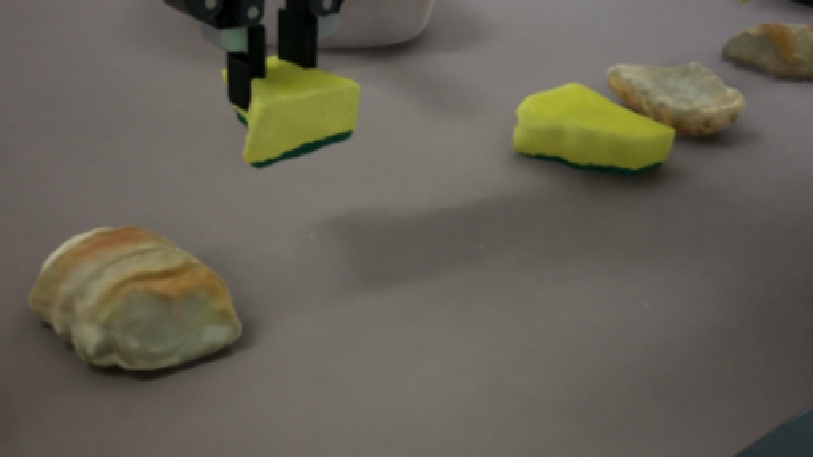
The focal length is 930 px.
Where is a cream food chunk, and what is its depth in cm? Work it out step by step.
Location: (683, 99)
Opposite edges: (622, 98), (742, 98)
Size in the image = 742 − 622 = 120 px
Real size ≈ 7.4 cm
Depth = focal length × real size / size in the image = 930 × 7.4 / 120 = 57.4 cm
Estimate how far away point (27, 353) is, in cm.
32.8
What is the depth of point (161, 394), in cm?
31.5
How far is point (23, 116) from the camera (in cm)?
52.2
